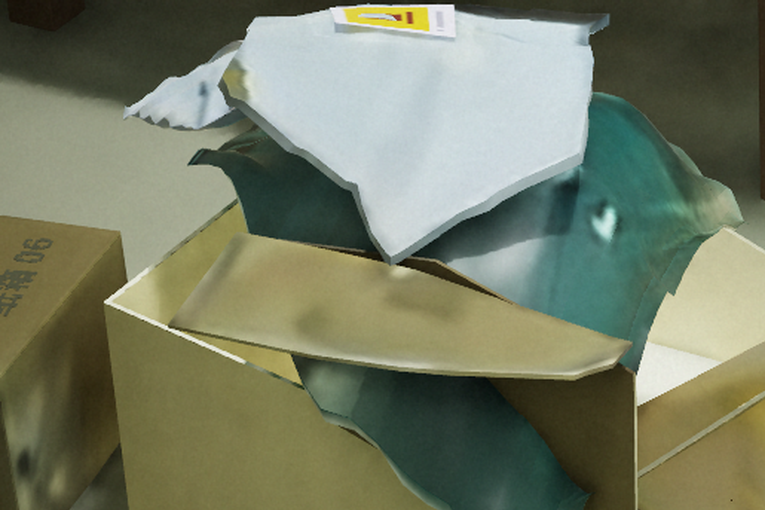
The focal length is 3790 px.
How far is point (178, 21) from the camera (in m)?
3.34
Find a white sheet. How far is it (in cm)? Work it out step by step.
Pixel: (496, 94)
Opposite edges: (269, 135), (587, 135)
Apparent size = 587 − 269 = 318 px
Actual size ≈ 20.3 cm
Depth = focal length × actual size / apparent size = 3790 × 20.3 / 318 = 241.9 cm
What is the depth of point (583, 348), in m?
2.31
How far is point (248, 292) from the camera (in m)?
2.36
